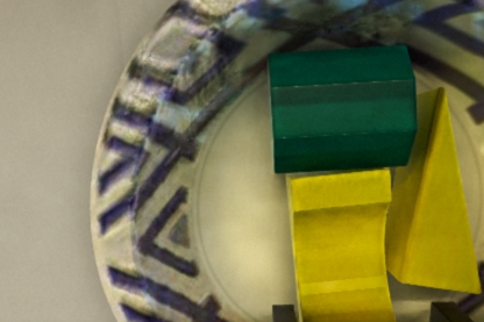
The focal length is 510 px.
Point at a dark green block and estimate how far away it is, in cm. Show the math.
Position in the image: (313, 100)
Edge pixels: (268, 113), (416, 104)
Size in the image = √((416 − 268)² + (113 − 104)²) = 148 px
Real size ≈ 4.0 cm
Depth = focal length × real size / size in the image = 510 × 4.0 / 148 = 13.8 cm
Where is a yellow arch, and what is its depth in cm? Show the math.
Position in the image: (360, 299)
Edge pixels: (294, 271), (384, 263)
Size in the image = √((384 − 294)² + (271 − 263)²) = 90 px
Real size ≈ 2.9 cm
Depth = focal length × real size / size in the image = 510 × 2.9 / 90 = 16.4 cm
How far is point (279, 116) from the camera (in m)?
0.14
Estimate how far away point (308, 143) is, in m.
0.14
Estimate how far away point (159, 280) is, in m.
0.15
